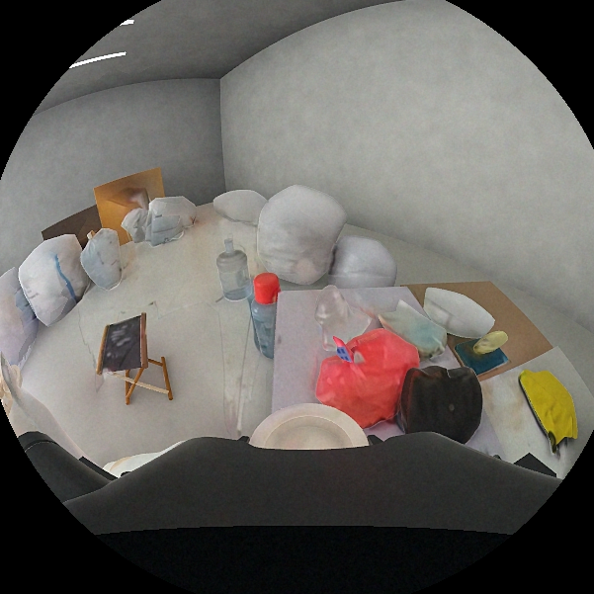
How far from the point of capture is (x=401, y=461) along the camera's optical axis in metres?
0.018

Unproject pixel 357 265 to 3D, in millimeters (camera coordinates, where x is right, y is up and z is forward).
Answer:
(312, 163, 1113)

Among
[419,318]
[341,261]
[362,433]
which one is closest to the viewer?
[362,433]

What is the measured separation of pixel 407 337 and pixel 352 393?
24.3 centimetres

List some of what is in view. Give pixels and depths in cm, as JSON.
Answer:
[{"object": "yellow cloth", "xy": [531, 384], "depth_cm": 33.3}, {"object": "folding stool", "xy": [122, 342], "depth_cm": 74.9}, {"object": "red plastic bag", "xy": [365, 391], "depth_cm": 38.2}]

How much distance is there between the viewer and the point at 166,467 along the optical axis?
0.048ft

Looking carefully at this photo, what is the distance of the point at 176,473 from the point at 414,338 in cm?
60.6

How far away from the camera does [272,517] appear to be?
0.033 feet

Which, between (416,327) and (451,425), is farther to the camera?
(416,327)

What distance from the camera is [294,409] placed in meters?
0.129

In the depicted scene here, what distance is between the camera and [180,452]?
0.019 m

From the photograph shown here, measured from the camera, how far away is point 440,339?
50.7 centimetres

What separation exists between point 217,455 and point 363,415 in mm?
418

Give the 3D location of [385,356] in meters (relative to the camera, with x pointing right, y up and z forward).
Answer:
(0.182, -0.123, 0.422)

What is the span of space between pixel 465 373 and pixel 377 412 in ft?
0.737

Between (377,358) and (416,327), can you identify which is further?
(416,327)

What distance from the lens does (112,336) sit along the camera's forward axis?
77.4cm

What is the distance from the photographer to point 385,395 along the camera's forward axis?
37.4 centimetres
